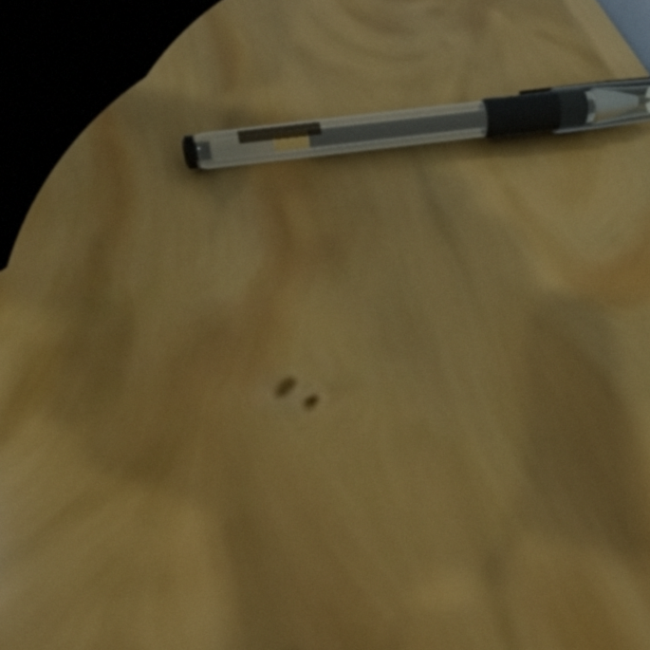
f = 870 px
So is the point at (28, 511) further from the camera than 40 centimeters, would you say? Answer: No
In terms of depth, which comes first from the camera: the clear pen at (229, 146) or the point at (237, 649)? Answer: point at (237, 649)
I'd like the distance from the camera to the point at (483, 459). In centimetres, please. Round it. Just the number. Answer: 18
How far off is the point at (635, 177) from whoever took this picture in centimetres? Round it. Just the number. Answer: 25
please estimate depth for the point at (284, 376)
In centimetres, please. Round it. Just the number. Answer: 20
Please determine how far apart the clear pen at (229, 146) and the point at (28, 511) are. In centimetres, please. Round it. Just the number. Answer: 11
